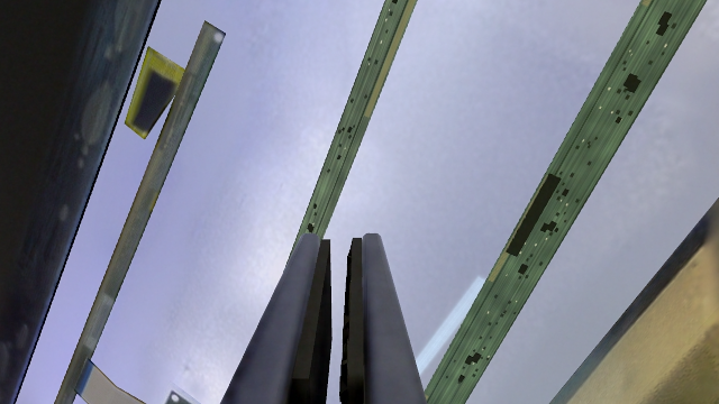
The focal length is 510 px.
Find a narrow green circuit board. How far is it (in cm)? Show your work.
Position in the image: (384, 45)
Opposite edges: (338, 126), (363, 136)
Apparent span = √((363 − 338)² + (136 − 126)²) = 27 px
True span ≈ 1.2 cm
Depth = focal length × true span ÷ apparent span = 510 × 1.2 ÷ 27 = 22.7 cm
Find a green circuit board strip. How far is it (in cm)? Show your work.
Position in the image: (584, 159)
Opposite edges: (538, 185), (580, 210)
Apparent span = √((580 − 538)² + (210 − 185)²) = 49 px
True span ≈ 2.0 cm
Depth = focal length × true span ÷ apparent span = 510 × 2.0 ÷ 49 = 20.8 cm
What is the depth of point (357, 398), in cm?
6.2
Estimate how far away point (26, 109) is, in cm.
26.3
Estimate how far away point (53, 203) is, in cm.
27.6
